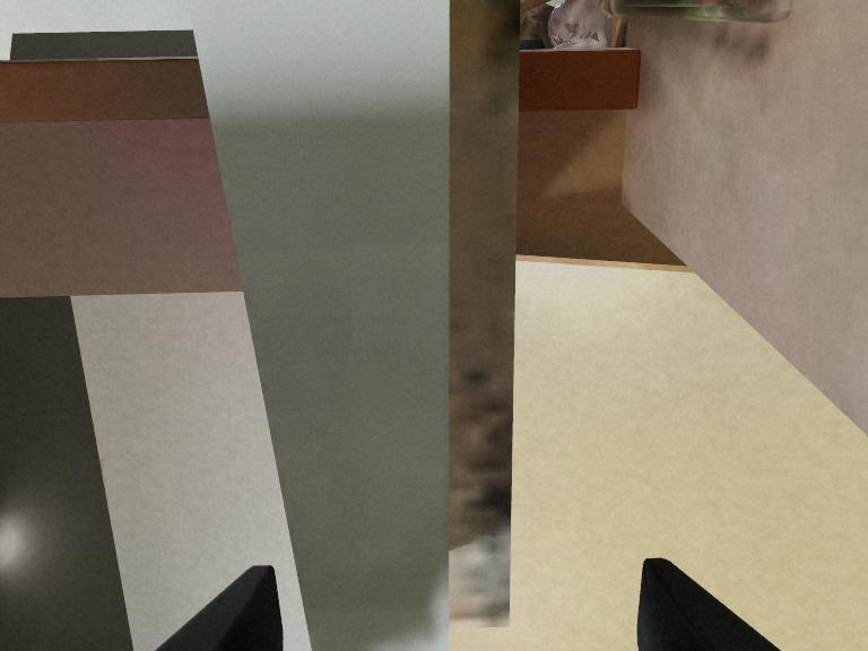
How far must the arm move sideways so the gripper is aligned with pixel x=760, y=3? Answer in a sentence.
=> The sideways correction needed to align the end effector with pixel x=760, y=3 is 17 cm to the right.
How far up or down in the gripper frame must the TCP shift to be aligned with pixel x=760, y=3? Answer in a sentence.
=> The up/down offset of pixel x=760, y=3 from the tool axis, in the gripper frame, is 5 cm up.
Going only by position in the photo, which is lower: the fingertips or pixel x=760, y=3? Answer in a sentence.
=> In the photo, the fingertips appear lower than pixel x=760, y=3.
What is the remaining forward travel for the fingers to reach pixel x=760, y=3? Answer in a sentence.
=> The gripper's remaining advance to be level with pixel x=760, y=3 is 41 cm.
